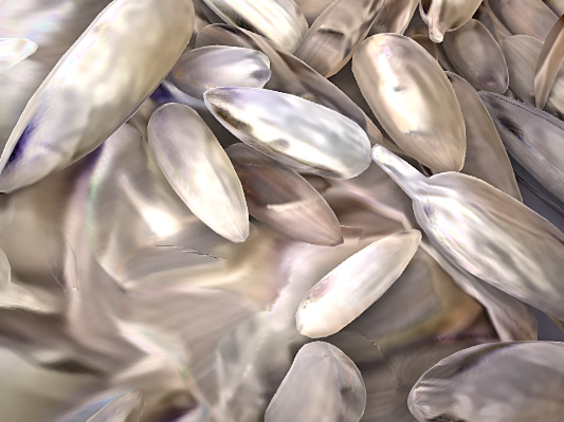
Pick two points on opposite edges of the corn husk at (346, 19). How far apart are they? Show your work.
Physical size ≈ 4.8 cm
Edge pixels: (328, 6), (366, 33)
Size in pixels = √((366 - 328)² + (33 - 6)²) = 47 px
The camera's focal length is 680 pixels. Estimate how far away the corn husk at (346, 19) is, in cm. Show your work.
Depth = focal length · physical size / size in pixels = 680 · 4.8 / 47 = 69.4 cm
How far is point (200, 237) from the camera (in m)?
0.578
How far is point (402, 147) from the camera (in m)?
0.638
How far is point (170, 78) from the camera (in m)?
0.657
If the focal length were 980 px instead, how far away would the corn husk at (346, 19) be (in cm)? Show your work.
Depth = focal length · physical size / size in pixels = 980 · 4.8 / 47 = 100.1 cm
